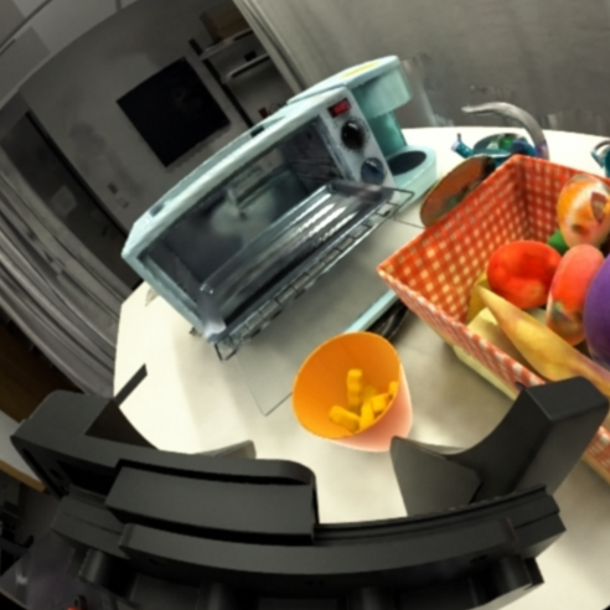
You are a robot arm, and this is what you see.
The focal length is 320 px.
Q: What distance is the tan pointed wedge at x=521, y=325 from the camera at?
A: 15.5 centimetres.
Q: What distance separates the surface at x=454, y=108 from the camera?
A: 95.5 centimetres.
Q: Estimate depth: the orange patterned toy at x=580, y=221.
A: 14.8 centimetres.
Q: How much deeper does the metal baking tray at x=220, y=295 sit in the image than the surface at x=533, y=189?
A: 11.9 centimetres.
Q: Does the camera see the surface at x=72, y=479 from a shorter distance than the surface at x=575, y=82? (Y/N)
A: Y.
Q: what is distance of the surface at x=186, y=212 to the camera
A: 30.5 centimetres.
